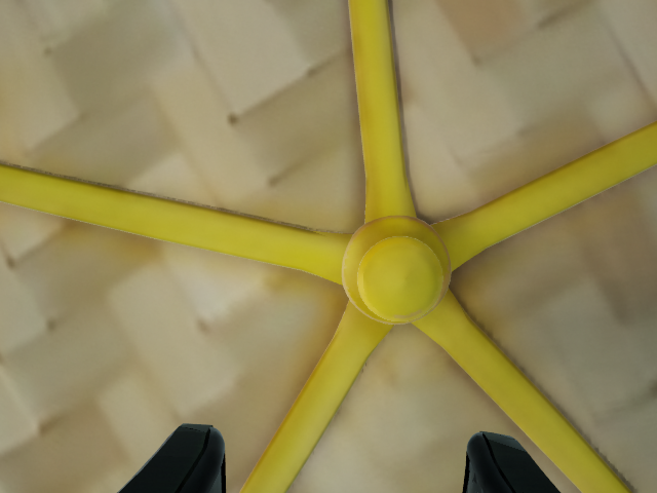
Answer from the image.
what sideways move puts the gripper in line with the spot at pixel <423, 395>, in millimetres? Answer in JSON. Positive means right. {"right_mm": 14}
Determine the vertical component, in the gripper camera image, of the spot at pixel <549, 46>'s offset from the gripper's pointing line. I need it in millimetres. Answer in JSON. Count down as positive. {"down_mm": -46}
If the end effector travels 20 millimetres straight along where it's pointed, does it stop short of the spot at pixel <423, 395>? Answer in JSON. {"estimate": true}
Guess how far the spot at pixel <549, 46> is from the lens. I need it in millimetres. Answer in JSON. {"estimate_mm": 161}
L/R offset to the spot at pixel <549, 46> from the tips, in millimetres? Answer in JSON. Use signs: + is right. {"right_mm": 36}
